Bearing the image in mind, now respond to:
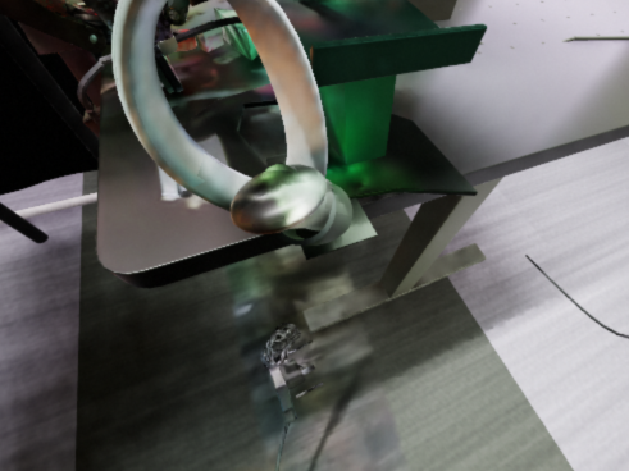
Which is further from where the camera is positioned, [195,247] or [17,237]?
[17,237]

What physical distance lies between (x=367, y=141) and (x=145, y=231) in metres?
0.14

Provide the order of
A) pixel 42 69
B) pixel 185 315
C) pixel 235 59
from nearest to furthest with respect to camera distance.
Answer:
pixel 235 59, pixel 42 69, pixel 185 315

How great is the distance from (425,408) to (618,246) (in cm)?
112.9

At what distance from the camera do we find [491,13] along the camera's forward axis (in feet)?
1.15

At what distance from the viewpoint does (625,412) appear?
2.786 ft

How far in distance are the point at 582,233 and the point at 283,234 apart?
1.58 meters

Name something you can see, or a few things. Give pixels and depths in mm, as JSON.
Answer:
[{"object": "off-white oval ring", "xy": [240, 193], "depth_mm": 132}]

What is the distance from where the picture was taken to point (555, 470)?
0.79m

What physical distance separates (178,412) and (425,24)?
40.49 inches

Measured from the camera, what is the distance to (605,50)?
0.31 meters

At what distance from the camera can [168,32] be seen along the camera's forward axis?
0.20m

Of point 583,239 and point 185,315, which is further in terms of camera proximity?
point 583,239

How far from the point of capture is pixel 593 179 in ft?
4.42

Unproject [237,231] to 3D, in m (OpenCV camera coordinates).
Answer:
(-0.044, -0.003, 0.176)

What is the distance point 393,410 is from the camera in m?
0.86

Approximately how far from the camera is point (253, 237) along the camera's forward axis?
0.17m

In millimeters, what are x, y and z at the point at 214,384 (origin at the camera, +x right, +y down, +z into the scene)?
(-282, 429, 902)
